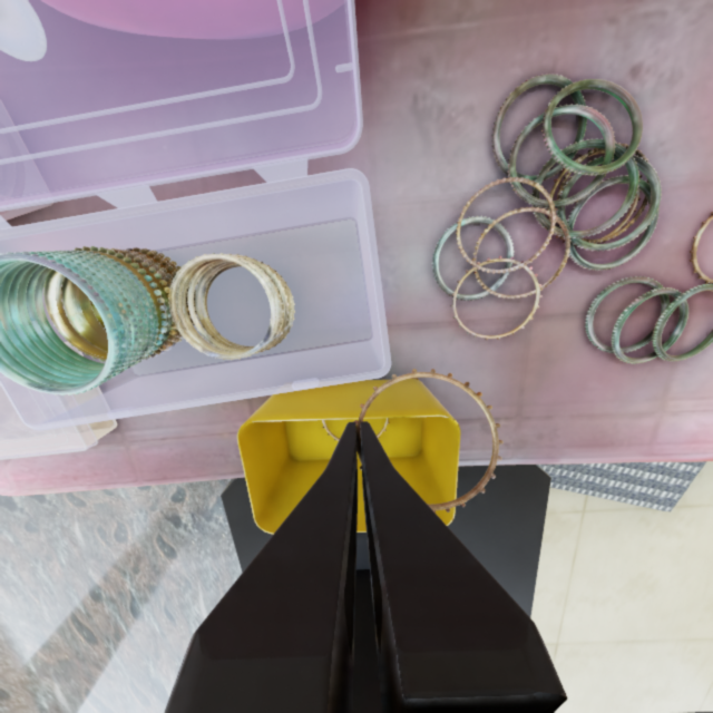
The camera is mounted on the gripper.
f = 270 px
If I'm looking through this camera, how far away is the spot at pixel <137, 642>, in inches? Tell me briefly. Depth: 39.5 inches.
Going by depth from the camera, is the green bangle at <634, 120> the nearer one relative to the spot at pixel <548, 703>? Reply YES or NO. NO
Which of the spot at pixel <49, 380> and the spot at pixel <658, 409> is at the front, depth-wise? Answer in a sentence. The spot at pixel <49, 380> is closest.
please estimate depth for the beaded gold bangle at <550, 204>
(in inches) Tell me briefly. 6.3 inches.
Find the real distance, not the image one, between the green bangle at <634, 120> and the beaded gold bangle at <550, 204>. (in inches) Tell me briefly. Approximately 2.3 inches.
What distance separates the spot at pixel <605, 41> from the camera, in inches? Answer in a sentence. It's roughly 6.1 inches from the lens.
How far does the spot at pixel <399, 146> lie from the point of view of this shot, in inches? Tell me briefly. Somewhere near 6.8 inches.
